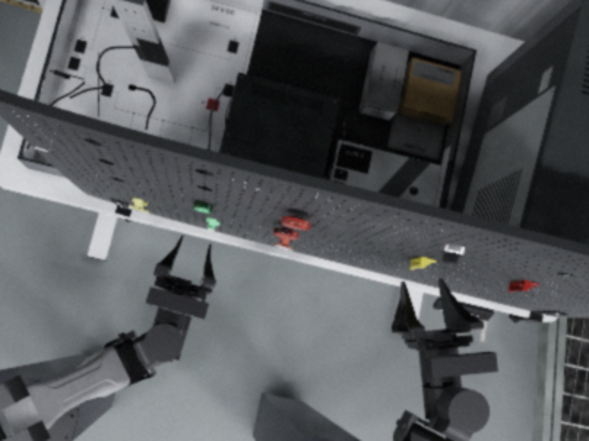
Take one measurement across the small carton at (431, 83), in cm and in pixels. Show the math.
Physical size ≈ 11.7 cm
Opposite edges: (422, 119), (436, 64)
Size in the image = √((436 - 422)² + (119 - 64)²) = 57 px
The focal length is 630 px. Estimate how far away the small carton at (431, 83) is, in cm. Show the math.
Depth = focal length · physical size / size in the image = 630 · 11.7 / 57 = 129.3 cm
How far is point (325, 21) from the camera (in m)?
1.310
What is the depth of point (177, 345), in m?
0.927
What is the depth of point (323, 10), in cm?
127.2
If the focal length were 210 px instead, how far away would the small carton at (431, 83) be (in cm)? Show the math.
Depth = focal length · physical size / size in the image = 210 · 11.7 / 57 = 43.1 cm
